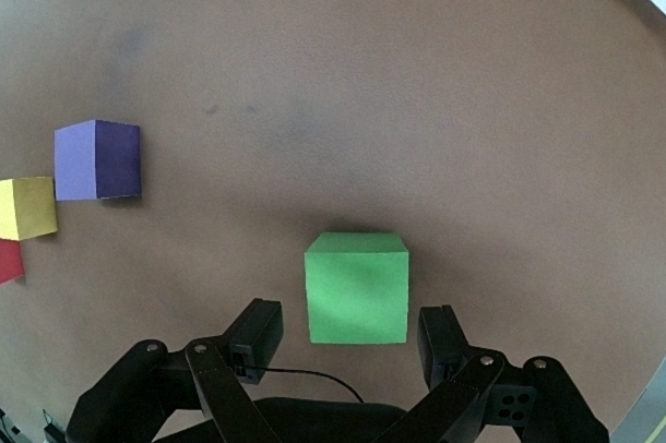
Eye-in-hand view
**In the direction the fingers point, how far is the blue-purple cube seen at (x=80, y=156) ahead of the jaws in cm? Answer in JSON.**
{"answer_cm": 2.0}

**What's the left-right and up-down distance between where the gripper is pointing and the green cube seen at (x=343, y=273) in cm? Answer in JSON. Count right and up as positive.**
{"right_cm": -0.6, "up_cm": 1.6}

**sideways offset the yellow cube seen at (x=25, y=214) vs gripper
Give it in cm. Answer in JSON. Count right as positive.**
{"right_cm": -33.6}

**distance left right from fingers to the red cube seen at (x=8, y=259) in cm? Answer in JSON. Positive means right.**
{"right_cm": -44.3}

